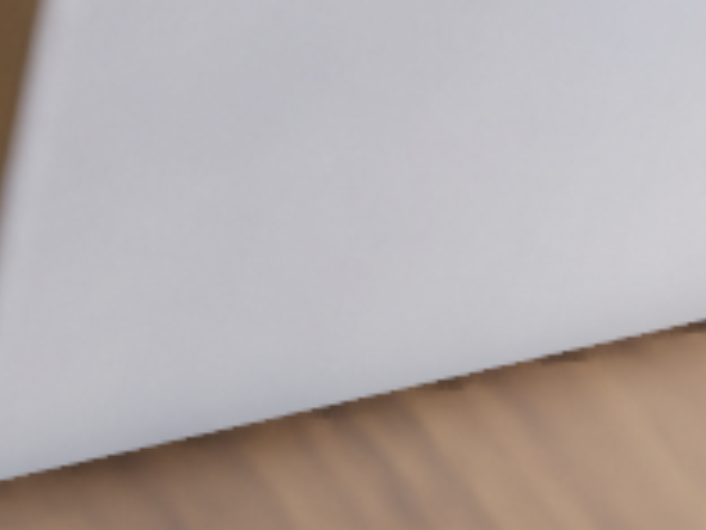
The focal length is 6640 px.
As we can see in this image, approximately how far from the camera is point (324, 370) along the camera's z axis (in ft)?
1.590

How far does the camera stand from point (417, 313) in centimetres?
48.6

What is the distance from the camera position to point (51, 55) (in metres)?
0.448

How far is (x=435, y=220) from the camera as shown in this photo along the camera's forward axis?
0.480 m

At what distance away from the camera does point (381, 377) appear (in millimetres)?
489

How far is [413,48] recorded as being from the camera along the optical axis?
1.530 feet

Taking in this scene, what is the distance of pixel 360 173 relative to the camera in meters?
0.472

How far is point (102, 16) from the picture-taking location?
44.8cm

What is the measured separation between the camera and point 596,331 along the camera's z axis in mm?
498

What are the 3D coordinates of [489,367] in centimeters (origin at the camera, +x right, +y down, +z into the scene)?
(1.0, 0.8, 49.4)
